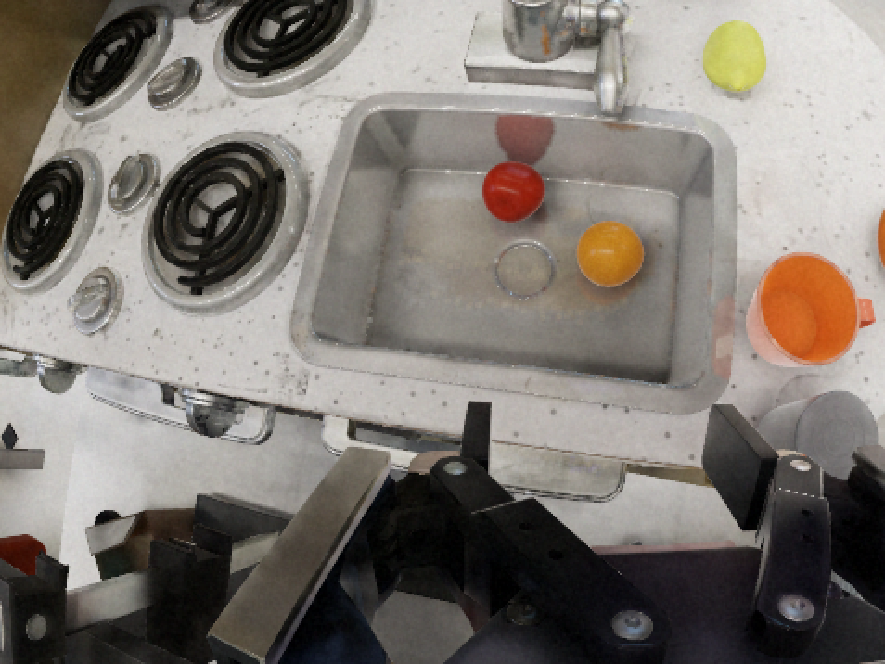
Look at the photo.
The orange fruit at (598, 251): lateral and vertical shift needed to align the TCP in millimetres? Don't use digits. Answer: Right: thirty millimetres and up: twenty-two millimetres.
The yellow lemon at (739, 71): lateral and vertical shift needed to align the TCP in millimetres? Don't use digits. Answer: Right: one hundred thirteen millimetres and up: one hundred thirty-nine millimetres.
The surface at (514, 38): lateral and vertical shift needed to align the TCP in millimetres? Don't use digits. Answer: Left: twenty-two millimetres and up: one hundred fifty-three millimetres.
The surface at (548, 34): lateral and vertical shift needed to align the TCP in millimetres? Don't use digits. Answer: Left: two millimetres and up: one hundred fifty-four millimetres.
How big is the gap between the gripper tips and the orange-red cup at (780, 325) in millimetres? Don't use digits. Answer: One hundred seventy-five millimetres.
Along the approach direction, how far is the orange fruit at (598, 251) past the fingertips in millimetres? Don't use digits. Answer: One hundred eighty-eight millimetres.
